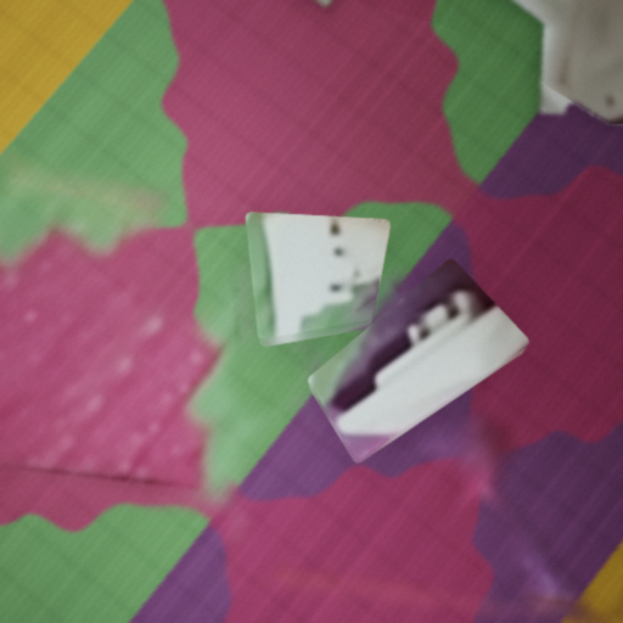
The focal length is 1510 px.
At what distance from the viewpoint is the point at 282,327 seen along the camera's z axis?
0.43 meters

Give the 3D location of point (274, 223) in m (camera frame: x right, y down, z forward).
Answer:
(-0.011, -0.026, 0.437)

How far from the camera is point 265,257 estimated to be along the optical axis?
43.5 centimetres

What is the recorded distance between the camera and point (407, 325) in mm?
430

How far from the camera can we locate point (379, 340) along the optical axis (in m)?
0.43

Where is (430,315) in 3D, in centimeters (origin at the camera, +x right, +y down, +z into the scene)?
(3.4, 0.1, 43.0)

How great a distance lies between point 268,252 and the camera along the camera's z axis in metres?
0.44

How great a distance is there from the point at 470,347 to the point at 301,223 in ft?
0.20

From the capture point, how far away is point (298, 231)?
437 mm

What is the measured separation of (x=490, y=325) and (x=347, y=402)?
0.05 meters

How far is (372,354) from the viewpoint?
0.43 m

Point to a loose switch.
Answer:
(315, 271)

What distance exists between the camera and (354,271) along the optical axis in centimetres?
43.4

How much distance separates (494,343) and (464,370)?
0.01 m

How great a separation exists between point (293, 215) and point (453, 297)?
5.2 centimetres
